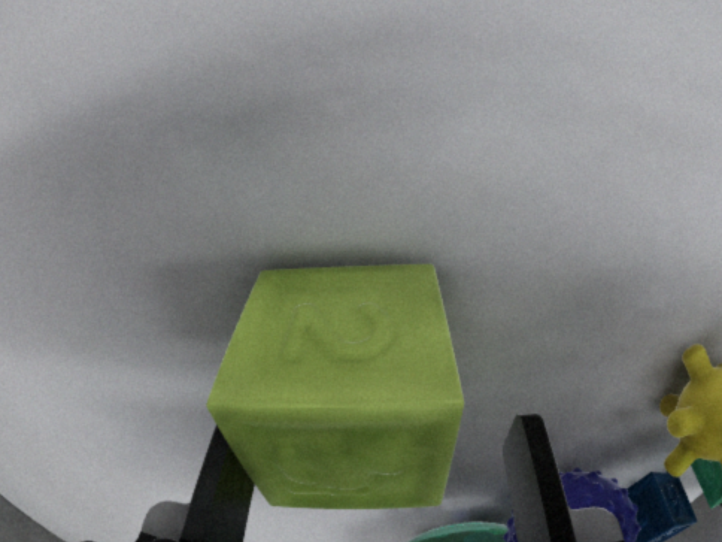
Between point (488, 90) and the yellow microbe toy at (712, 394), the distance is 16.2 cm.
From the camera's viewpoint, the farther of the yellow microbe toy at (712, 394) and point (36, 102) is the yellow microbe toy at (712, 394).
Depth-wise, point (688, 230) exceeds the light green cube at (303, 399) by 2.8 cm.
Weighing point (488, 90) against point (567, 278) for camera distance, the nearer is point (488, 90).
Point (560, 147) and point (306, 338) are 8.6 cm apart.
